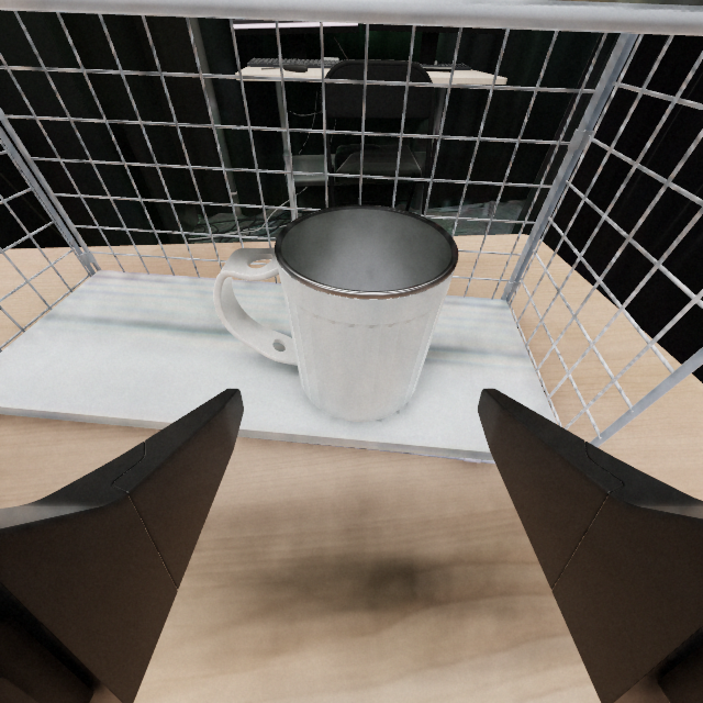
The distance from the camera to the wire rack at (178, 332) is 9.7 inches.
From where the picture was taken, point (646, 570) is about 2.2 inches away.
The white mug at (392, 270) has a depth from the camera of 7.7 inches.
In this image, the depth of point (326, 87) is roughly 44.3 inches.
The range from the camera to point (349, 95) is 45.0 inches.
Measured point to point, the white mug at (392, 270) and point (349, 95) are 51.1 inches apart.
